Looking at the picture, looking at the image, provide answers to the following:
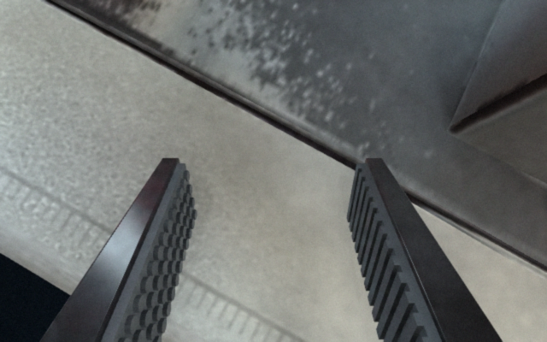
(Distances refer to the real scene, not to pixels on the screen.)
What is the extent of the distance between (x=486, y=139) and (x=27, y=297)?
755 millimetres

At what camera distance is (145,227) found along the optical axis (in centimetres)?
7.0

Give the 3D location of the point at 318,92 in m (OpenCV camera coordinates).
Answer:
(0.021, -0.036, 0.145)

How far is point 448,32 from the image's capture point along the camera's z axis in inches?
6.03

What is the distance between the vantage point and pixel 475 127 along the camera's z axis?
0.13m

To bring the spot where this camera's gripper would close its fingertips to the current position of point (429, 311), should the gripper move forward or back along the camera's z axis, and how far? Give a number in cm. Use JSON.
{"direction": "back", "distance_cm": 4.4}

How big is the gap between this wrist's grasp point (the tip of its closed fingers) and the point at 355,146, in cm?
5.9

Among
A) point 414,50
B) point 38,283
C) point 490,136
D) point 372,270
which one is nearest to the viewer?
point 372,270

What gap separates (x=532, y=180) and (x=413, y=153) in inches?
2.17

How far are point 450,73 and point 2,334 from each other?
0.80 meters

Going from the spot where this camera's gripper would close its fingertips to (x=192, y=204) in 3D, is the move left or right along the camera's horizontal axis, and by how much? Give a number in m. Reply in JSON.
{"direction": "left", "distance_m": 0.024}

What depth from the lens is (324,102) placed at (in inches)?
5.70

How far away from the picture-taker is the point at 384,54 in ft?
0.49

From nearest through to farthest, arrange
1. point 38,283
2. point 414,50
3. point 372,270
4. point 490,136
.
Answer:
point 372,270 → point 490,136 → point 414,50 → point 38,283

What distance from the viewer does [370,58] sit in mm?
149

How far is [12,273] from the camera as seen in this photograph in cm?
59.6

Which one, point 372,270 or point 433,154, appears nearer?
point 372,270

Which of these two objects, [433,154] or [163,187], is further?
[433,154]

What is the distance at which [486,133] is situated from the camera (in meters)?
0.13

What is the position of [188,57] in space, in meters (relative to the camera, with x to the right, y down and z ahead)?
(-0.039, -0.052, 0.146)

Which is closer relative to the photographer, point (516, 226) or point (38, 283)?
point (516, 226)

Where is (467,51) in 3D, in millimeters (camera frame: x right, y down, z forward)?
(93, -57, 152)

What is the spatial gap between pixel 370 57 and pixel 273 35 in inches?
1.86

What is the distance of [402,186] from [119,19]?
0.496 ft

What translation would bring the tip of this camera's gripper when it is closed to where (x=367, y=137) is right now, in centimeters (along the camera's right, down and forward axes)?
(4.2, -2.1, 4.3)

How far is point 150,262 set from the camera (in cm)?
6.5
